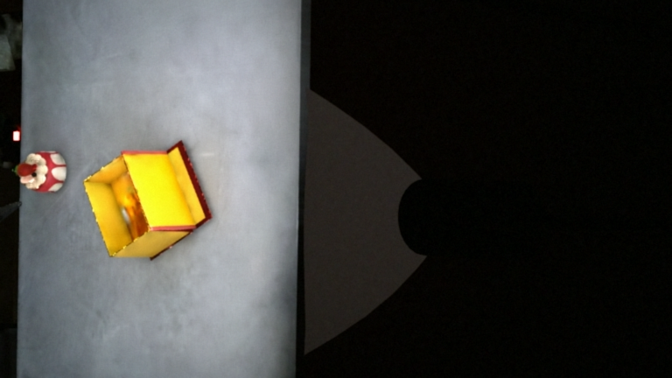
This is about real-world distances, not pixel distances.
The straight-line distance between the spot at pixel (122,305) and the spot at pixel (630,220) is 3.2 feet.
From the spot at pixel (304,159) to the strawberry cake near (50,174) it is 1.6 feet.
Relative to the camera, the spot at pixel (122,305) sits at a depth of 11.2 feet.
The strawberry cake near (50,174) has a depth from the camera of 11.4 feet.
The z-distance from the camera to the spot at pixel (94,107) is 11.3 feet.
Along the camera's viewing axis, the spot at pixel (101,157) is 11.3 feet out.
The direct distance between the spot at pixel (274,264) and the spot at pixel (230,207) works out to 0.4 feet.
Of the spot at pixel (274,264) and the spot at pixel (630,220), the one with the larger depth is the spot at pixel (274,264).
